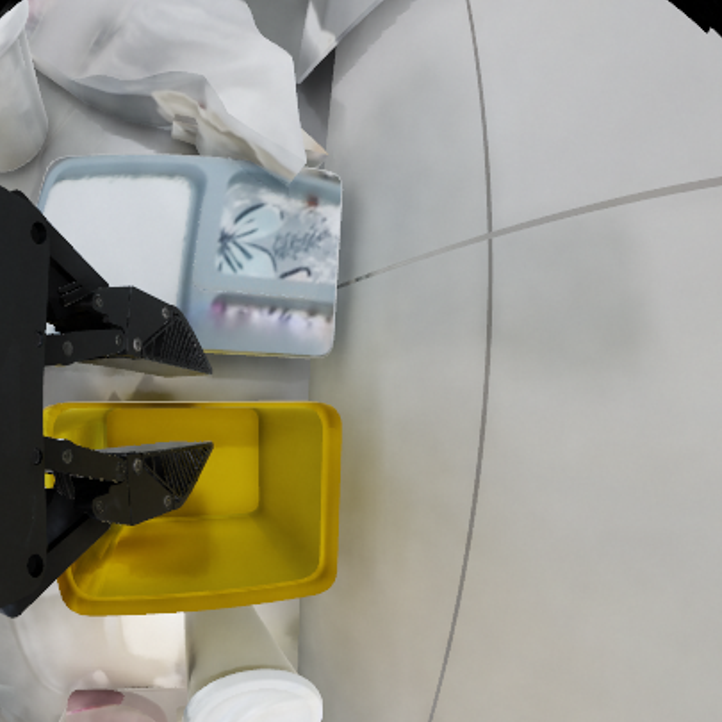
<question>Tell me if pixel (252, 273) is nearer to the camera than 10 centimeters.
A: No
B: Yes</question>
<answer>A</answer>
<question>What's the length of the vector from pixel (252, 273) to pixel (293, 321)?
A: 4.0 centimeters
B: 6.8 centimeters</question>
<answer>A</answer>
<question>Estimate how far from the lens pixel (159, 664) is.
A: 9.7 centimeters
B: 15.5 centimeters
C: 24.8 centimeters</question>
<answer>C</answer>
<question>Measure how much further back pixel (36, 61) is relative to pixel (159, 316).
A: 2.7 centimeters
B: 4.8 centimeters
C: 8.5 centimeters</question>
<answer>B</answer>
